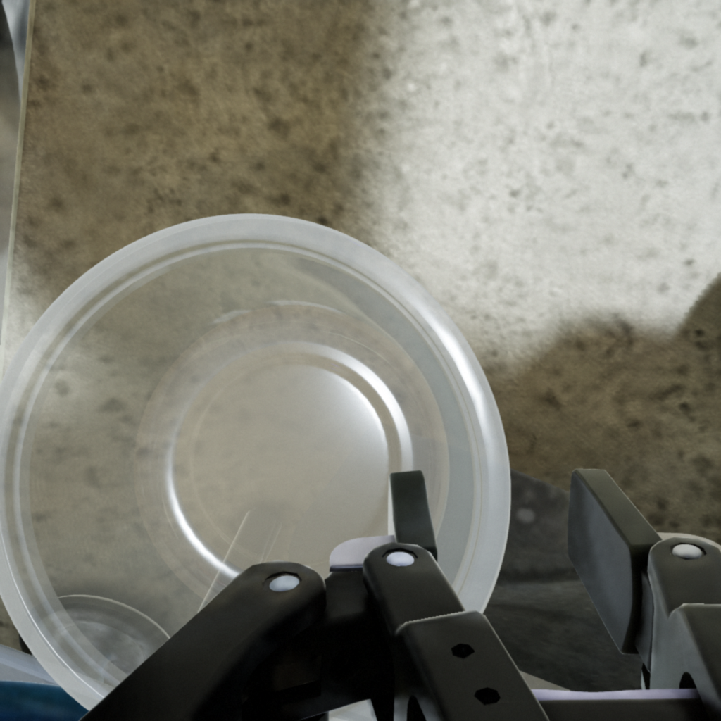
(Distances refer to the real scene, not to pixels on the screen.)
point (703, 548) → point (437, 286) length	0.146 metres
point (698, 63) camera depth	0.210 metres
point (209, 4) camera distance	0.225 metres
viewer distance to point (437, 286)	0.253 metres
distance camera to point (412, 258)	0.250 metres
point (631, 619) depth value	0.132 metres
